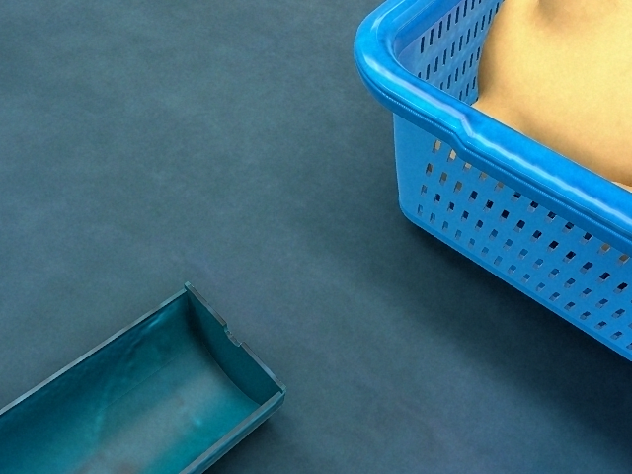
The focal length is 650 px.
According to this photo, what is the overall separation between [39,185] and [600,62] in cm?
26.6

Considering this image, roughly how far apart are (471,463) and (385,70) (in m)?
0.160

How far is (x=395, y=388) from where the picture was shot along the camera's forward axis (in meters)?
0.279

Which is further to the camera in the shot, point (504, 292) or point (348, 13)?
point (348, 13)

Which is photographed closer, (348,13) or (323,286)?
(323,286)

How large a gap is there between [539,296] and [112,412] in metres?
0.191

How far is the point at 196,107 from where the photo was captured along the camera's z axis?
368 millimetres

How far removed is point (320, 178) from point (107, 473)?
7.00 inches

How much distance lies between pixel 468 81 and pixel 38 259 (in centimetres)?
23.0

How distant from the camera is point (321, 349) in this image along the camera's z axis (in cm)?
28.6

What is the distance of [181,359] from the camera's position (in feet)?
0.873

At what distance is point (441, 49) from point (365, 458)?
18.1 centimetres

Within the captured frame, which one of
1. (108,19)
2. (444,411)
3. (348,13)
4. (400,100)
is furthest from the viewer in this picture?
(348,13)

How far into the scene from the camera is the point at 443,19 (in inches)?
11.13

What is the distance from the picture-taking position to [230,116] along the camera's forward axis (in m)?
0.367

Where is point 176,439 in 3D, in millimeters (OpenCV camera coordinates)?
(-54, 79, 252)

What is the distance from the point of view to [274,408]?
23.5 centimetres

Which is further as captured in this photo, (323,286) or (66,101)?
(66,101)

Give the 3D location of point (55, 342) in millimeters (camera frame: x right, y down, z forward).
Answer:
(-110, 44, 274)

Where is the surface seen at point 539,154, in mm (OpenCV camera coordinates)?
(75, -28, 217)

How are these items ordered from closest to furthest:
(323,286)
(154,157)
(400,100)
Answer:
(400,100)
(323,286)
(154,157)

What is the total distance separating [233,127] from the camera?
361 mm

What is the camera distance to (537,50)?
288 millimetres
